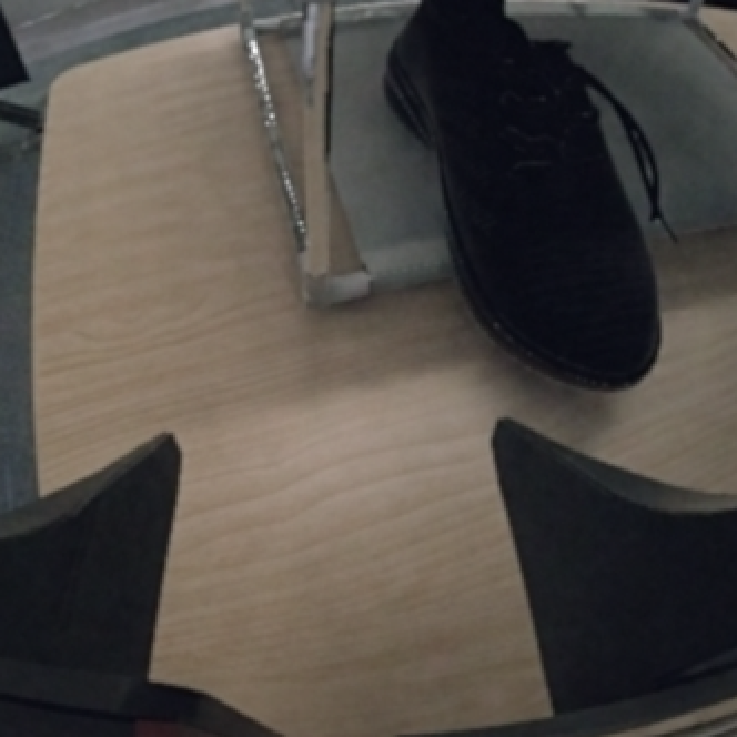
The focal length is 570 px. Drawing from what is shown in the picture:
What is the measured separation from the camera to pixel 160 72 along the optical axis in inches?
14.79

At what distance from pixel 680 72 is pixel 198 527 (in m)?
0.518

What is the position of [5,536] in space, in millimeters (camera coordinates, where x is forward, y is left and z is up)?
(66, 51, -24)

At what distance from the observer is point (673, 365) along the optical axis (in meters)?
0.290

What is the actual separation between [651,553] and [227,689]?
207 mm

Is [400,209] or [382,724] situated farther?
[400,209]

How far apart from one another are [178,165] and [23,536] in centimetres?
31.4

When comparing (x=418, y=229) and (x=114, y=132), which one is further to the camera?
(x=114, y=132)

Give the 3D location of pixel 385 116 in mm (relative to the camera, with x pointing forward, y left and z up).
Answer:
(349, -13, 166)

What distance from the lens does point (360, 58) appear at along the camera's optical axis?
0.376 m

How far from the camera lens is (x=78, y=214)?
0.315 m

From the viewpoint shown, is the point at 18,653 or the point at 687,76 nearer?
the point at 18,653

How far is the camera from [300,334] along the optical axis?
28.7 cm

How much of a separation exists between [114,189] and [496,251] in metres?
0.241

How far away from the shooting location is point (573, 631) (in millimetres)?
100

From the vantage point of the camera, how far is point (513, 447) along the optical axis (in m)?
0.135

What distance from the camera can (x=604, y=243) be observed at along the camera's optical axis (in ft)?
0.759
